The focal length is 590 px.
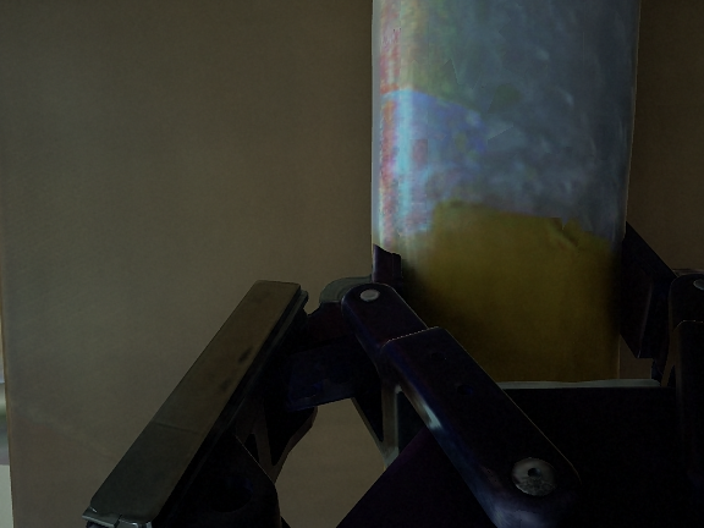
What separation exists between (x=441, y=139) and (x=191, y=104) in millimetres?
105

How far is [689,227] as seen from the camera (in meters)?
0.196

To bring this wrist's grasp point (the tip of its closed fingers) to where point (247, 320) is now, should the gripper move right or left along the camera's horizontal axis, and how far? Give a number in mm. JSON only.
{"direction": "left", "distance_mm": 60}

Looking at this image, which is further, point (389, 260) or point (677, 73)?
point (677, 73)

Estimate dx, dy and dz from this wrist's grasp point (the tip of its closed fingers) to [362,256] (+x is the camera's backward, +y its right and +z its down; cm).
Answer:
(-3.3, -3.7, 0.2)

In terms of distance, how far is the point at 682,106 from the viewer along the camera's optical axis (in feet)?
0.643

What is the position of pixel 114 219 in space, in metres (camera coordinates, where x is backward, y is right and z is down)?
(-0.208, -0.082, -0.015)

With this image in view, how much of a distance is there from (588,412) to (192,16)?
18.3 cm

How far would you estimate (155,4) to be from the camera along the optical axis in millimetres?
208

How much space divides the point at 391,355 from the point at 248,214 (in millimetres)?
120

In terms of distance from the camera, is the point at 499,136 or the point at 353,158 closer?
the point at 499,136

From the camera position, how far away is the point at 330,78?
0.668 ft

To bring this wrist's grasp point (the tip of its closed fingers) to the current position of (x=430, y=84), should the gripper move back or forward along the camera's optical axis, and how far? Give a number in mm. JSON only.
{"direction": "back", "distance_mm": 30}

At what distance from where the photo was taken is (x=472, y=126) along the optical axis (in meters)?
0.138

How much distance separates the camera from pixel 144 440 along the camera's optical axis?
0.083 meters

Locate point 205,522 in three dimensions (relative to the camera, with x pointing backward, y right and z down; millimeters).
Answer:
(-75, -18, 32)

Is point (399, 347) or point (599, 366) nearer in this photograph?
point (399, 347)

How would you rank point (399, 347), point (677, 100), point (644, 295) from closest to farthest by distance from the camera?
point (399, 347)
point (644, 295)
point (677, 100)

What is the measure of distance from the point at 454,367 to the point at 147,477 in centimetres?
4.6

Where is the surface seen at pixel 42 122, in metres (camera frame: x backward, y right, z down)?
(-0.210, -0.107, -0.049)

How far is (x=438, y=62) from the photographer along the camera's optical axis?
0.455ft

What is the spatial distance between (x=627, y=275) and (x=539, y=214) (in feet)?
0.089

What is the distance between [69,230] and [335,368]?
0.132 metres

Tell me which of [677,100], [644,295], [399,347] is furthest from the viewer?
[677,100]

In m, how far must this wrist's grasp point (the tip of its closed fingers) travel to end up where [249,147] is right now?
0.091

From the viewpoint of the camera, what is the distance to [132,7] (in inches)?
8.19

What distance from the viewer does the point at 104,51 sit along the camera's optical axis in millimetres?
209
